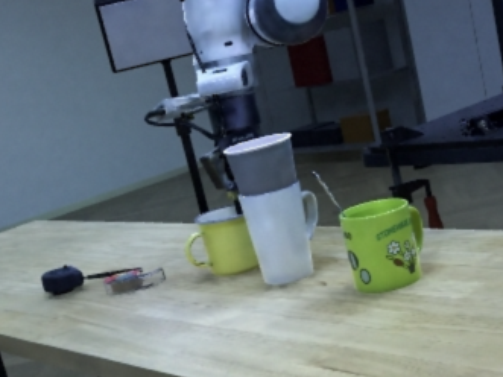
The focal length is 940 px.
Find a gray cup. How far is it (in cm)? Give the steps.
Position in the image: (263, 160)
Edge pixels: (232, 174), (292, 157)
Span in the image = √((292 − 232)² + (174 − 157)²) = 62 px
True span ≈ 8.2 cm
Depth = focal length × true span ÷ span in the image = 940 × 8.2 ÷ 62 = 124.3 cm
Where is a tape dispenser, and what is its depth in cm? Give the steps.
Position in the image: (137, 275)
Edge pixels: (105, 286), (164, 275)
Span in the image = √((164 − 105)² + (286 − 275)²) = 60 px
True span ≈ 9.0 cm
Depth = focal length × true span ÷ span in the image = 940 × 9.0 ÷ 60 = 141.0 cm
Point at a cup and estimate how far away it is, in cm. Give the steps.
Position in the image: (280, 254)
Edge pixels: (275, 191), (300, 280)
Span in the image = √((300 − 275)² + (280 − 191)²) = 92 px
True span ≈ 12.6 cm
Depth = focal length × true span ÷ span in the image = 940 × 12.6 ÷ 92 = 128.7 cm
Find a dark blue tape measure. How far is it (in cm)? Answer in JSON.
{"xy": [70, 280], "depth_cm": 148.6}
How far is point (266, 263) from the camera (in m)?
1.259
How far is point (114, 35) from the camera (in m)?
1.811
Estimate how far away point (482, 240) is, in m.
1.249
